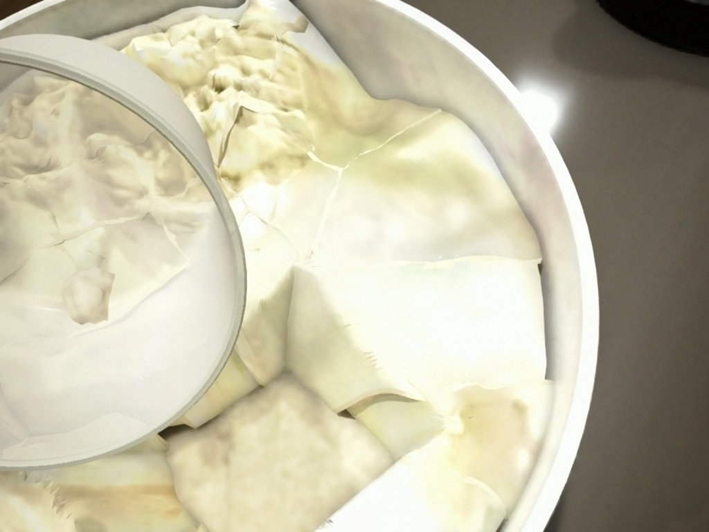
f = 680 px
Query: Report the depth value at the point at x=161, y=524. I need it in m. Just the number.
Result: 0.144
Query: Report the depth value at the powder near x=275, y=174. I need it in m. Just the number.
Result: 0.157
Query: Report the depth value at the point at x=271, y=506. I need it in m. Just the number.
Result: 0.153
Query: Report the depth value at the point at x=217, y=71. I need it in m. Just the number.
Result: 0.159
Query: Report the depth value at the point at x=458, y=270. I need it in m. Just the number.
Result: 0.147
